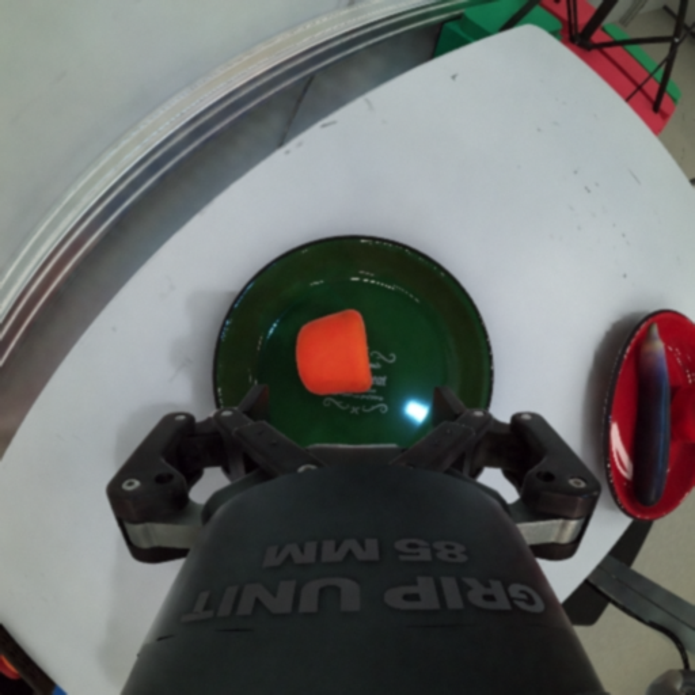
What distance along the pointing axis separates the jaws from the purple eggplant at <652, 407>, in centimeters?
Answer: 7.0
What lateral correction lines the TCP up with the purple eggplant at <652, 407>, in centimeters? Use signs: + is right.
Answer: 32.6
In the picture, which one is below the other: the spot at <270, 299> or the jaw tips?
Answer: the jaw tips
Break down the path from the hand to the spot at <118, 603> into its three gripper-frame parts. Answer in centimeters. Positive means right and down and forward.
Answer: [-26.8, 27.9, 1.3]
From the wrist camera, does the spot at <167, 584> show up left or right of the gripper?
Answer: left
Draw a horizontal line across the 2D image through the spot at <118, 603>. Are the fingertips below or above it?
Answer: above
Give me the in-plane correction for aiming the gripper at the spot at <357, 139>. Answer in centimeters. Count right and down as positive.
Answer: [0.8, -20.8]
